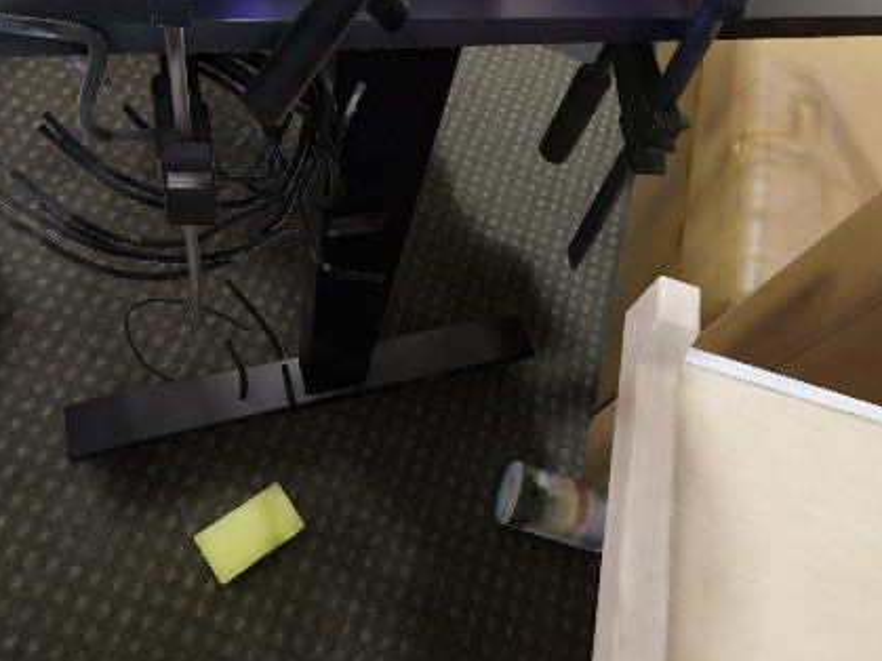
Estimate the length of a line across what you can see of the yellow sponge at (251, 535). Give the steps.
True span: about 6.9 cm
Endpoints: (233, 509), (264, 555)
Span in the image = sqrt((264 - 233)^2 + (555 - 509)^2) = 55 px
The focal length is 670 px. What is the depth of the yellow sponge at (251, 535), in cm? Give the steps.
Depth = focal length * true span / span in the image = 670 * 6.9 / 55 = 84.1 cm
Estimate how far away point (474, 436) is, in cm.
99.3
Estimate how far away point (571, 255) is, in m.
0.510
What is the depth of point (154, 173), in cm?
106.2
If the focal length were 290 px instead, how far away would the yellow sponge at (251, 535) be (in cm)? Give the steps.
Depth = focal length * true span / span in the image = 290 * 6.9 / 55 = 36.4 cm
